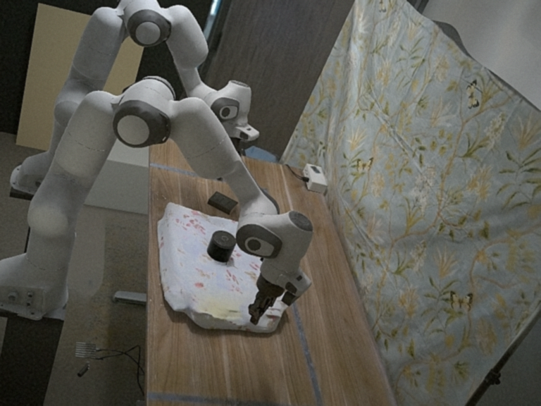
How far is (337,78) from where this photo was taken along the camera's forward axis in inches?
107.29

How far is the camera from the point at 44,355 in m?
1.80

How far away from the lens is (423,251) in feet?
6.43

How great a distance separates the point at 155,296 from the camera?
6.292ft

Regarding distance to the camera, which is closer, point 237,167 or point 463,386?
point 237,167

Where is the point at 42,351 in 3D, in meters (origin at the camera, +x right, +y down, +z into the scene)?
(-0.622, 0.405, 1.790)

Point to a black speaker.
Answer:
[220, 254]

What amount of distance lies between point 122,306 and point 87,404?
56.9 cm

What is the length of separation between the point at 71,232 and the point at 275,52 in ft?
8.09

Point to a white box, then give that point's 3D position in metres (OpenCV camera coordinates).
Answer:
[315, 174], at (0.190, -0.119, 2.747)

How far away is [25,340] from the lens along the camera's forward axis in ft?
5.76

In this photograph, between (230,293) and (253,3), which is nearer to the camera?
(230,293)

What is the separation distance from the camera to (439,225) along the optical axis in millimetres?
1897

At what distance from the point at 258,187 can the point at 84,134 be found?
44.1 centimetres

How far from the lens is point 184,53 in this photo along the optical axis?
1918 mm

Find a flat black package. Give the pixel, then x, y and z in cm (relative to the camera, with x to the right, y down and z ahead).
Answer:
(220,201), at (-18.3, -0.4, 238.3)

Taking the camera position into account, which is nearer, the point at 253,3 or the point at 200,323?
the point at 200,323

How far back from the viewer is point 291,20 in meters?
3.69

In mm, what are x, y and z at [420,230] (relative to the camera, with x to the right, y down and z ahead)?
(451, 82, 1978)

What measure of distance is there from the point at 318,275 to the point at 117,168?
1.57 m
